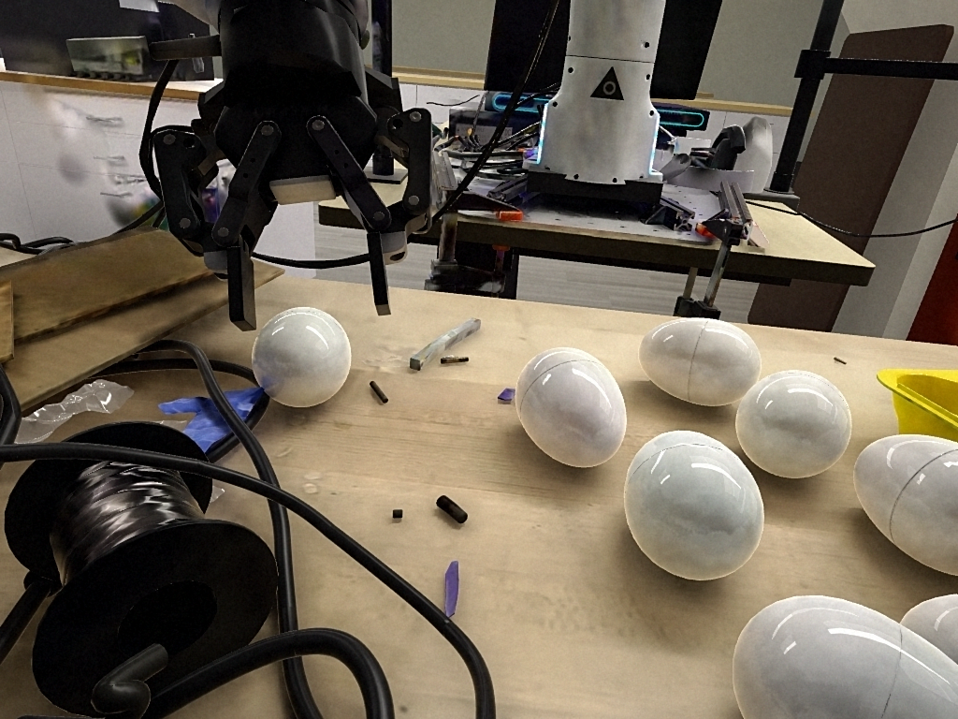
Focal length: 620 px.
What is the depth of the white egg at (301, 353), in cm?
29.1
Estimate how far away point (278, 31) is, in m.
0.302
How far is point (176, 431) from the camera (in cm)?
18.9
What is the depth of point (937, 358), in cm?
41.7
